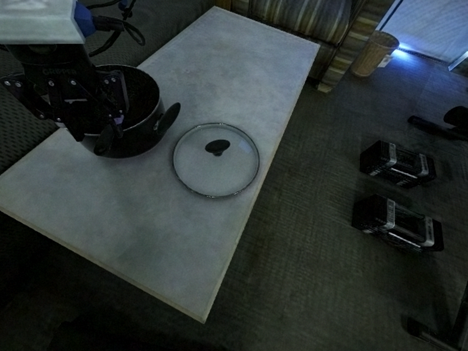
Operator: Could you figure out which of the clear glass pot lid seen at (227, 152) and the dumbbell seen at (385, 157) is farther away? Return JSON.
Robot: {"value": "dumbbell"}
Operator: Check whether the width of the clear glass pot lid seen at (227, 152) is under 50 cm. Return JSON.
Robot: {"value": true}
Operator: Set the gripper width for the dumbbell seen at (385, 157): how wide is it? Measure in centimeters. Return JSON.
Robot: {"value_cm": 19.9}
